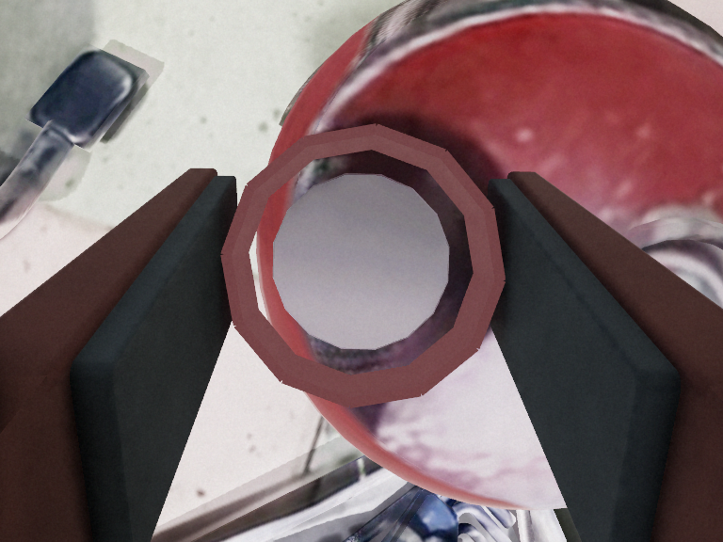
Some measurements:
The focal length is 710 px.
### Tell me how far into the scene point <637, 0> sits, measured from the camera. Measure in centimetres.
Somewhere near 13.7cm.

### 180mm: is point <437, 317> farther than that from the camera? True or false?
False

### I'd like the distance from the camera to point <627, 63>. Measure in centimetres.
The camera is 12.5cm from point <627, 63>.

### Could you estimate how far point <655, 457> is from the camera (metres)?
Roughly 0.053m.

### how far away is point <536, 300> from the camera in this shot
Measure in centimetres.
Estimated at 7.8cm.

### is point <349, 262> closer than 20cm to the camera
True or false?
True

